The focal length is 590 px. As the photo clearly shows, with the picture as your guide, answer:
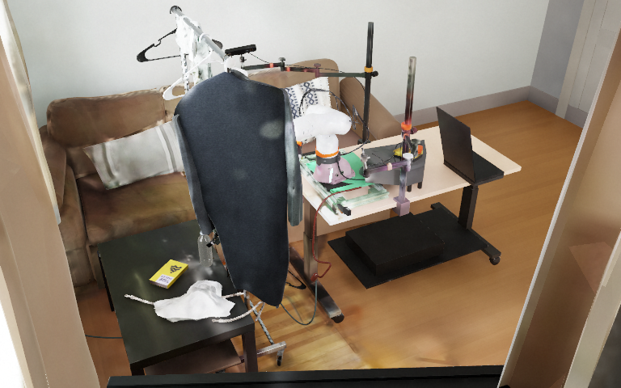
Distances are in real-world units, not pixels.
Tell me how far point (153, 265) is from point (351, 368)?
1137 mm

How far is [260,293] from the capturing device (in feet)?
8.73

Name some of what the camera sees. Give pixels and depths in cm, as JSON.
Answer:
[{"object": "white cloth", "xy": [195, 305], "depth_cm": 268.0}, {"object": "laptop", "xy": [459, 134], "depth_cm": 297.5}, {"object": "white plastic hanger", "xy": [168, 93], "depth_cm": 232.6}, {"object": "grey striped cushion", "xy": [132, 158], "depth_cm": 362.0}, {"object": "dark cloth", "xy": [235, 145], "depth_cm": 227.3}, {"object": "metal clothes stand", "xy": [264, 352], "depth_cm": 294.8}]

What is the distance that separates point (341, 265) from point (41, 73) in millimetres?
2250

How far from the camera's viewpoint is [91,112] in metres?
3.63

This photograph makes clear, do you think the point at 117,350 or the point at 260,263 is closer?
the point at 260,263

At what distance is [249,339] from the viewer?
269.1 centimetres

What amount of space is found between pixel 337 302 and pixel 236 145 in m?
1.47

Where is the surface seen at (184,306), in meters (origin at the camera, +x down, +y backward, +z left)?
(0.511, -2.668, 0.570)

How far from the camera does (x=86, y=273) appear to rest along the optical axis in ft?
11.27

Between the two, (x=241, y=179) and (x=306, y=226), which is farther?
(x=306, y=226)

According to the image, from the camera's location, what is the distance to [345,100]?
170.71 inches

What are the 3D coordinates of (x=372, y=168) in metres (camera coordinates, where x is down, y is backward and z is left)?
(-0.103, -2.376, -0.250)

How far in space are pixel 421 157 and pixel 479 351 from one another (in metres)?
1.07

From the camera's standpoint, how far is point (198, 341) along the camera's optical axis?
2.56 metres

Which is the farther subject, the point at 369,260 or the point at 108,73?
the point at 108,73

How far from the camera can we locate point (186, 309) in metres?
2.66

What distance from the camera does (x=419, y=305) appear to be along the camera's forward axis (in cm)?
340.2
